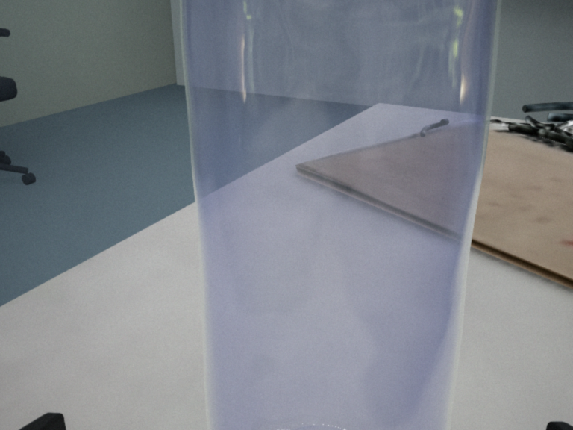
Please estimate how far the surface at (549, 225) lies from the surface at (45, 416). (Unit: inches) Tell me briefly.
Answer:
About 16.2 in.
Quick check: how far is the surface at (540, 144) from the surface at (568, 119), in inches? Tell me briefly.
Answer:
They're about 4.0 in apart.
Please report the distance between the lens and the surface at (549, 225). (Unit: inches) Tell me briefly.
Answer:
Approximately 17.2 in.
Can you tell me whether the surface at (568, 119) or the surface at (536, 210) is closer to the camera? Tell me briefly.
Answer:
The surface at (536, 210).
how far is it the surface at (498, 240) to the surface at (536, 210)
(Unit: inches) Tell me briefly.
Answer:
My estimate is 2.9 in.
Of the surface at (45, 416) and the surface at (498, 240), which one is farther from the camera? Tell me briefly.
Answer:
Probably the surface at (498, 240).
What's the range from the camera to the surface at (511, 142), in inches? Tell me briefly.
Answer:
It's 25.2 in away.
